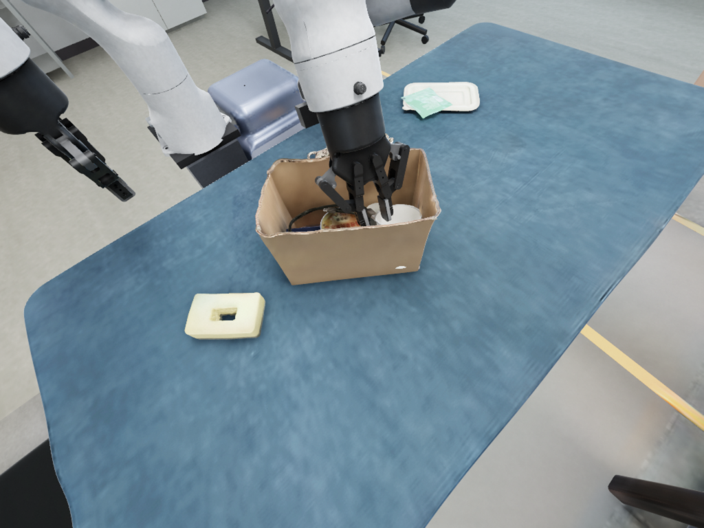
(1) what is distance of the sponge block at (x=218, y=306) to the camera
Use cm.
Solution: 45.4 cm
(2) how far away is pixel (x=276, y=207) from the camera in this shot
Use cm.
Solution: 44.5 cm
(3) Give me the depth of pixel (x=132, y=365). Use cm.
Solution: 45.6 cm
(4) Estimate the camera's range to the green sachet at (x=427, y=104). Use cm.
Solution: 69.8 cm
(5) Determine whether pixel (x=569, y=520) is positioned farther from the camera than pixel (x=572, y=113). Return a boolean.
Solution: True
